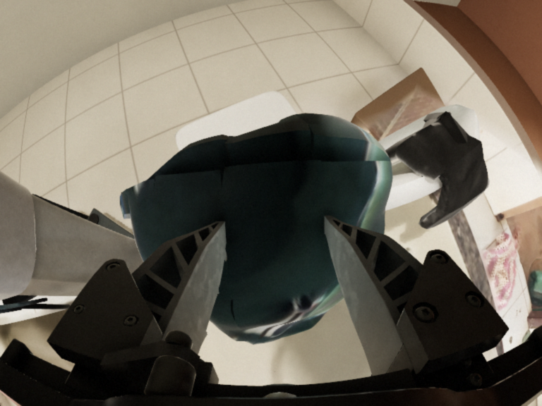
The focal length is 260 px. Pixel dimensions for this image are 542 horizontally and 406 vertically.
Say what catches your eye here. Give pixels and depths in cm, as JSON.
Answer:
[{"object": "pink rag", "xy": [507, 257], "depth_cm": 106.3}, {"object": "black cloth", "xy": [425, 156], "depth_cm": 15.9}]

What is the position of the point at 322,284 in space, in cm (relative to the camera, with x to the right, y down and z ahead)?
(2.5, 4.0, 12.0)

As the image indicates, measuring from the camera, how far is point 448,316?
1.57 inches

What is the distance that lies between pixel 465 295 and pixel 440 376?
0.02 meters

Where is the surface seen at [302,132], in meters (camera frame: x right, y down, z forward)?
(0.016, -0.036, 0.124)

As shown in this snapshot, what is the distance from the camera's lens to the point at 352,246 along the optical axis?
79 millimetres

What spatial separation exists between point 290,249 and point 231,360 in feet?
0.77

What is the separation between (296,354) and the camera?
273 mm

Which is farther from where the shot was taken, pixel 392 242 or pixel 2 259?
pixel 2 259

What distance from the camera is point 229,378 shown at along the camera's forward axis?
260mm

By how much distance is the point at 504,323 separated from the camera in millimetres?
33

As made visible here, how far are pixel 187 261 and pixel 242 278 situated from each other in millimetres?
33

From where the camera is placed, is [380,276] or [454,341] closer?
[454,341]

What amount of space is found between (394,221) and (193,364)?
1.153 feet

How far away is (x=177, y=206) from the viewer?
0.12 m

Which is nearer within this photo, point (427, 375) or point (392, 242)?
point (427, 375)

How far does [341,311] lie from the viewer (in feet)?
0.95

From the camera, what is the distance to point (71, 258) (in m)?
0.25
